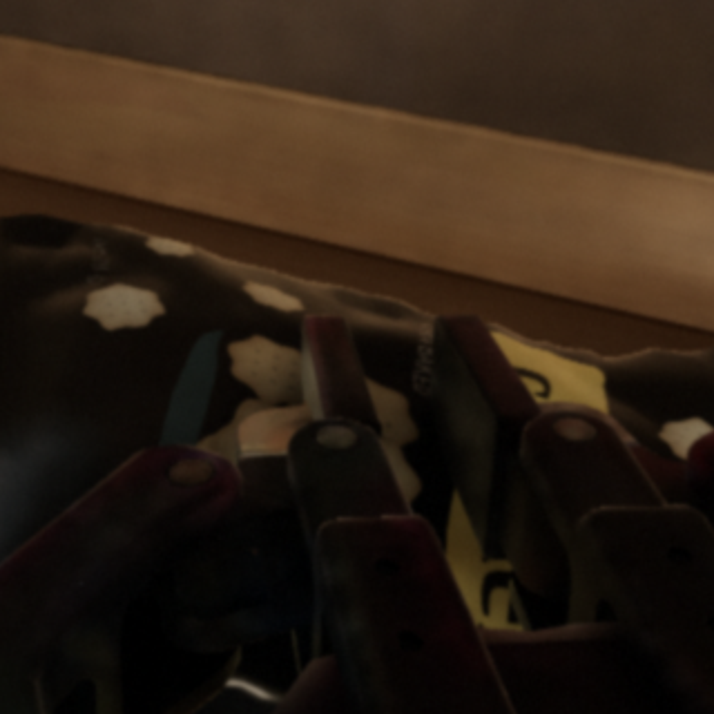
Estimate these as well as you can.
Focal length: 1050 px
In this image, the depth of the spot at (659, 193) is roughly two hundred twenty-four millimetres.
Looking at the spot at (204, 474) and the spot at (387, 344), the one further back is the spot at (387, 344).
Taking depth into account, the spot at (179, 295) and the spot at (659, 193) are one hundred six millimetres apart.
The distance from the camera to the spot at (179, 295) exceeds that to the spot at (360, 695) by ninety-seven millimetres.
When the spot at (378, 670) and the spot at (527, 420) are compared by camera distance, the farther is the spot at (527, 420).
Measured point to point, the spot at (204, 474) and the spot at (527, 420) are forty-five millimetres apart.
